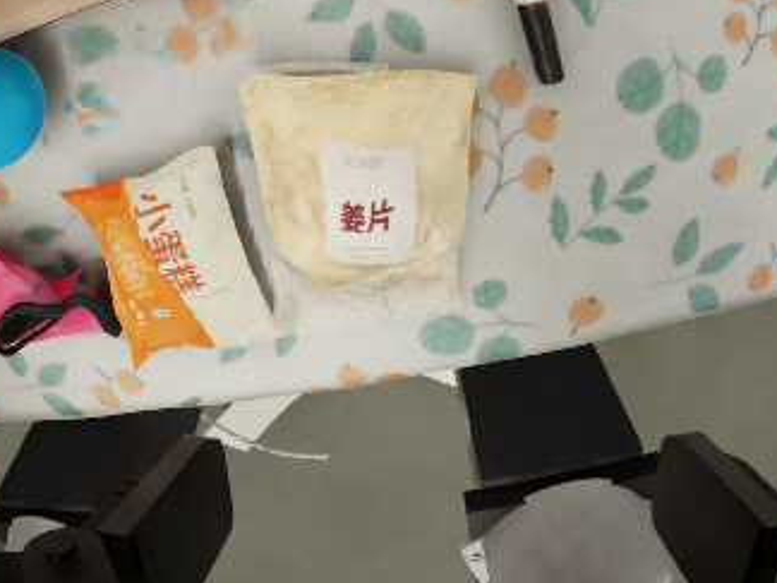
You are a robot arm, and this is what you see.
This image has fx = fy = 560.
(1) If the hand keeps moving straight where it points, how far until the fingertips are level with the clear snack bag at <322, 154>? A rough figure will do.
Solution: 15 centimeters.
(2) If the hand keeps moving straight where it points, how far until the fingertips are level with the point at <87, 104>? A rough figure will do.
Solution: 16 centimeters.
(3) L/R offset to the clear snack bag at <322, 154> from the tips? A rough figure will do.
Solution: Left 5 centimeters.
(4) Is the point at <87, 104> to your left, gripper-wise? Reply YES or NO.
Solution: YES.
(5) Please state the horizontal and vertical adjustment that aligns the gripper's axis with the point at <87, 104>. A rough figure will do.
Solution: Left 18 centimeters; up 10 centimeters.
